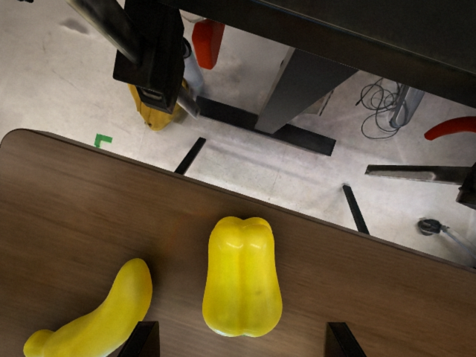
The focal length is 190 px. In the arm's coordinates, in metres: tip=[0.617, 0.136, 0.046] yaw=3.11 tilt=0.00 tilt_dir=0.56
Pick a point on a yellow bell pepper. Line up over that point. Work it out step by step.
Yellow bell pepper: pixel (240, 245)
Where the gripper would land: (240, 307)
Error right in the image ≈ 0.000 m
Error up in the image ≈ 0.029 m
Image right, in the arm's axes = (cos(yaw), sin(yaw)) = (cos(3.11), sin(3.11)) = (-1.000, 0.032)
Image up, in the arm's axes = (-sin(yaw), cos(yaw)) = (-0.032, -1.000)
Move = error right × image right + error up × image up = 0.000 × (-1.000, 0.032) + 0.029 × (-0.032, -1.000) = (-0.001, -0.029) m
New position = tip + move = (0.617, 0.136) + (-0.001, -0.029) = (0.616, 0.107) m
Length of the move = √((-0.001)² + (-0.029)²) = 0.029 m
Lined up already (within 0.02 m)? 0.029 ≥ 0.02, so no
